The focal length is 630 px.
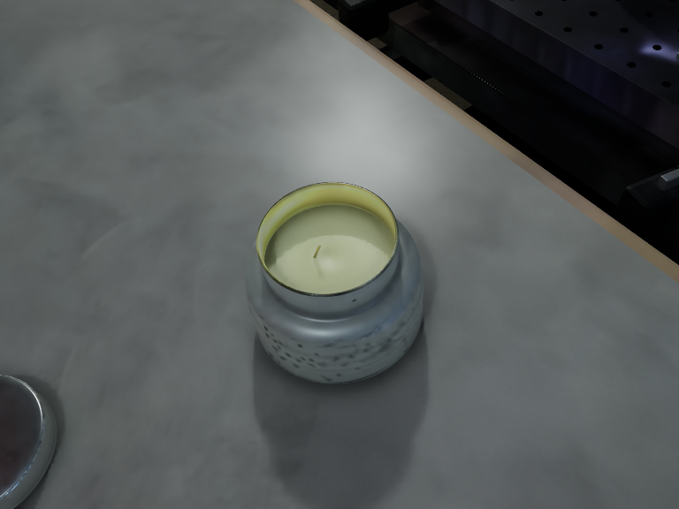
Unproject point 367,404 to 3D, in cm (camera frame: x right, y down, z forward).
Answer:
(1.2, 6.6, 27.8)

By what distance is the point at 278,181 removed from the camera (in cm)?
36.0

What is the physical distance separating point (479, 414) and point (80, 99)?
0.323 m

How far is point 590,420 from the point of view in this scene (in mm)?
266

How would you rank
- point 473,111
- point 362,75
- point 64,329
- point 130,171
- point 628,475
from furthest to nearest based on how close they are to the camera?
point 473,111 → point 362,75 → point 130,171 → point 64,329 → point 628,475

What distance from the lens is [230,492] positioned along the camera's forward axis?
0.260 m

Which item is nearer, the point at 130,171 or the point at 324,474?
the point at 324,474

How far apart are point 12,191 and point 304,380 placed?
8.57 inches

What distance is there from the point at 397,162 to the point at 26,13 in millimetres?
325

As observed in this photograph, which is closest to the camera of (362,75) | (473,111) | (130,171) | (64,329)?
(64,329)

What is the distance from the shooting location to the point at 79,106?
413 millimetres

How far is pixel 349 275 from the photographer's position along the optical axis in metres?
0.265

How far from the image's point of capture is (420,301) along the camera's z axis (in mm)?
276

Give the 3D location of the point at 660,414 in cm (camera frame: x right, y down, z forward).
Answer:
(13.5, 6.7, 26.5)

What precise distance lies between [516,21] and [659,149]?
13.0 cm

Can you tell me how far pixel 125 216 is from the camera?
0.353 meters

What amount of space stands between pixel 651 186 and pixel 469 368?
0.140 m

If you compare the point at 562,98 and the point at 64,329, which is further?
the point at 562,98

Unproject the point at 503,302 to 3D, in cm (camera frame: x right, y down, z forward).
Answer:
(7.9, 2.3, 30.2)

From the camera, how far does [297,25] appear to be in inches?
17.56

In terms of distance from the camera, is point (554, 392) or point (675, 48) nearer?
point (554, 392)

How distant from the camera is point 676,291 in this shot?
0.980ft

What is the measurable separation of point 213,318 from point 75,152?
0.517 feet
